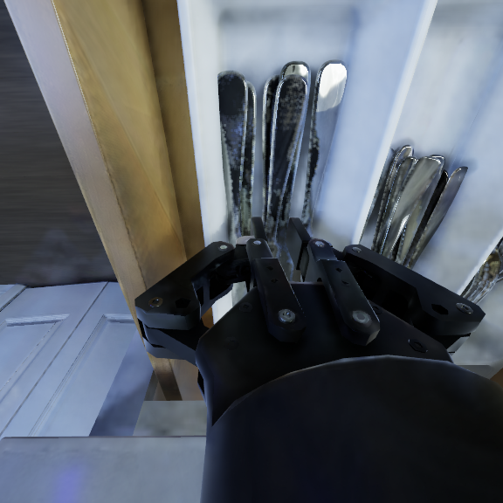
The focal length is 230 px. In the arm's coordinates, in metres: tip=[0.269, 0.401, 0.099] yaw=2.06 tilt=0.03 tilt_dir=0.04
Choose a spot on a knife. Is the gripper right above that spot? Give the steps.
Knife: at (290, 108)
Going straight down, the gripper lands at: (272, 221)
Offset right in the picture ≈ 0.001 m
Offset up in the picture ≈ 0.075 m
Picture right, in the arm's axes = (cos(yaw), sin(yaw)) = (cos(2.06), sin(2.06)) = (-0.470, 0.883)
Picture up, in the arm's axes = (-sin(yaw), cos(yaw)) = (-0.883, -0.470)
Move = offset right × picture right + offset up × picture up = 0.001 × (-0.470, 0.883) + 0.075 × (-0.883, -0.470) = (-0.067, -0.034) m
New position = tip + move = (0.269, 0.401) + (-0.067, -0.034) = (0.202, 0.367) m
Distance to move = √((-0.067)² + (-0.034)²) = 0.075 m
Lined up (within 0.02 m)? 0.075 ≥ 0.02, so no
